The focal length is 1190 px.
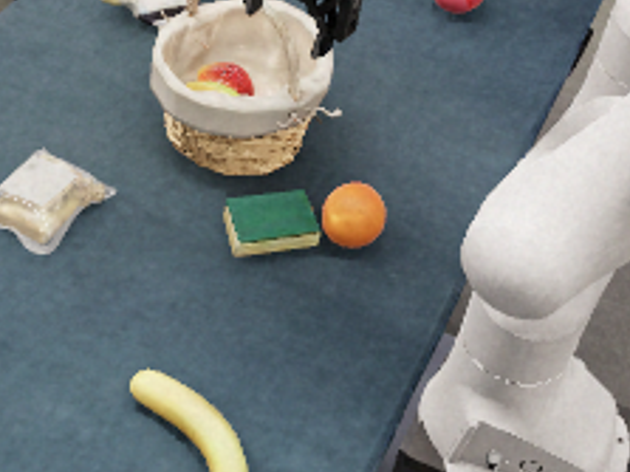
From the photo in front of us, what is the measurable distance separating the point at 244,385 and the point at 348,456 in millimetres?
134

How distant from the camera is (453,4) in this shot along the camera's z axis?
5.593 feet

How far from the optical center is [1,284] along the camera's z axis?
51.88 inches

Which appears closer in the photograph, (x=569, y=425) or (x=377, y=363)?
(x=569, y=425)

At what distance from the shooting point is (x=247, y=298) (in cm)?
134.3

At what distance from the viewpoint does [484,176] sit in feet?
4.986

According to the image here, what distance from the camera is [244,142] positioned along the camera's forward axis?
1404 millimetres

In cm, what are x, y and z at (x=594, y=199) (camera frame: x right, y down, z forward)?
(21.5, -2.8, 90.1)

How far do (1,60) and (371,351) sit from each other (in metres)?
0.627

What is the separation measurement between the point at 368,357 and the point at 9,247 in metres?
0.413

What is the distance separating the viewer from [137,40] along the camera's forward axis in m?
1.612

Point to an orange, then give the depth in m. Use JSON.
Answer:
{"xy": [348, 224], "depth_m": 1.359}

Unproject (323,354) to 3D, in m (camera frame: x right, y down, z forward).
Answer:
(0.010, 0.127, 1.303)

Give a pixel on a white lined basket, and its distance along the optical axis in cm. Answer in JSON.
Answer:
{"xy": [261, 52], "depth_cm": 153.2}

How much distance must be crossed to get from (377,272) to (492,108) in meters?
0.354

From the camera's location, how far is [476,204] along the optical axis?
148.4 centimetres

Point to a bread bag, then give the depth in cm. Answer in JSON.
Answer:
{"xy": [35, 207], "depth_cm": 133.5}

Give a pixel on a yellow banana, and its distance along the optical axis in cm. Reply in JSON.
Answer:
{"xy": [201, 425], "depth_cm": 119.0}

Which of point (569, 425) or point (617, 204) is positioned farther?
point (569, 425)

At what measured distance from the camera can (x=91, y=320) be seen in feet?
4.262

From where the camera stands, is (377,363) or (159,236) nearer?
(377,363)
